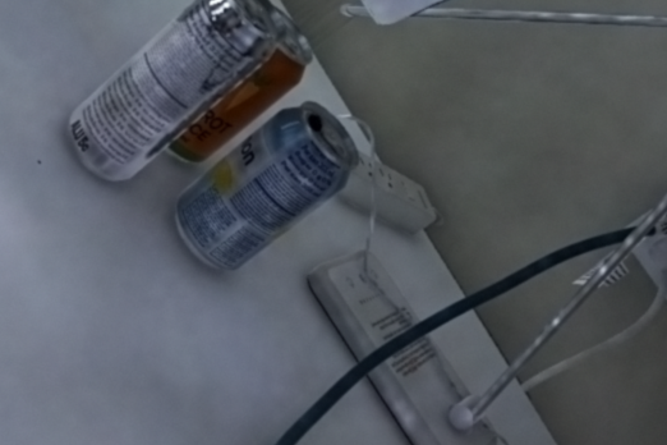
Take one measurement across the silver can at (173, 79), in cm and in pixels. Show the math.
Actual span ≈ 5.8 cm
Edges: (143, 46), (205, 113)
Span in pixels = √((205 - 143)² + (113 - 46)²) = 91 px
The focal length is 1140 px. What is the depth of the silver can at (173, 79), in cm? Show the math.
Depth = focal length · actual span / span in pixels = 1140 · 5.8 / 91 = 72.7 cm
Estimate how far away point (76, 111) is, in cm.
75.2
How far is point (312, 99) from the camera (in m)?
1.110
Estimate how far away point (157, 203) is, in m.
0.779
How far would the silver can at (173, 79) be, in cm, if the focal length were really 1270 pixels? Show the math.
Depth = focal length · actual span / span in pixels = 1270 · 5.8 / 91 = 80.9 cm
